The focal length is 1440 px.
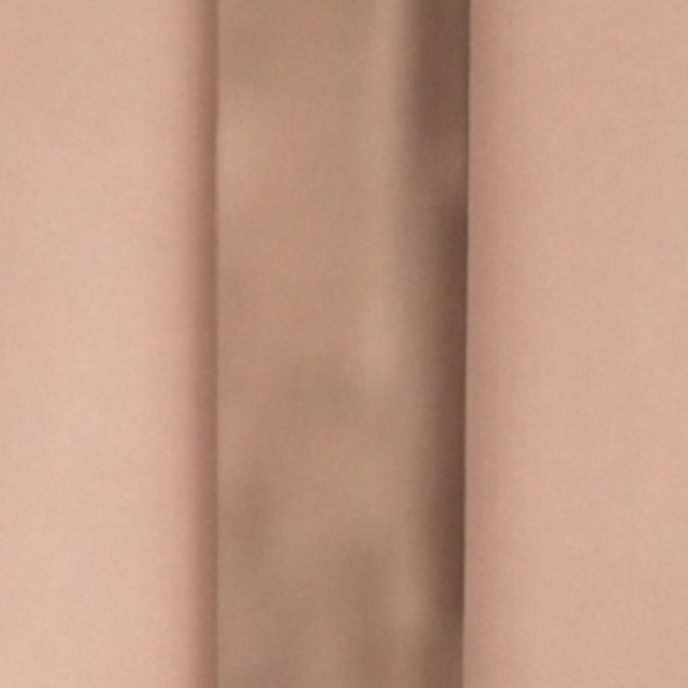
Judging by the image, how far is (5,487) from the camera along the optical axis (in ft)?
0.50

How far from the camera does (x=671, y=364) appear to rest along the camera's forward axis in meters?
0.15

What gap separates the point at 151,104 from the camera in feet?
0.52

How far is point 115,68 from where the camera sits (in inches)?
6.21

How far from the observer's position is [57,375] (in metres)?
0.15

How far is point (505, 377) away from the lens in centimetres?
15.4

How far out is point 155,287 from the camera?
155 mm

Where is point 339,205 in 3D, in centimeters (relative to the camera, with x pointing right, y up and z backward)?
(-0.1, 1.4, -14.7)

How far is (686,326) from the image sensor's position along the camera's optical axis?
6.08 inches

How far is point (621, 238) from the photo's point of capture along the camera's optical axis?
0.16m
